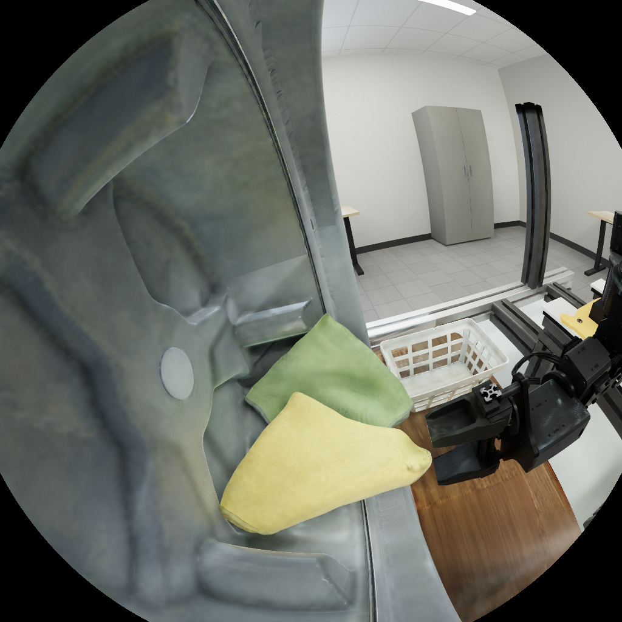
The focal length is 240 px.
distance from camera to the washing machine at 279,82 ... 8 cm
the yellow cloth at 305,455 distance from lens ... 12 cm
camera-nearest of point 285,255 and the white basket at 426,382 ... Point 285,255
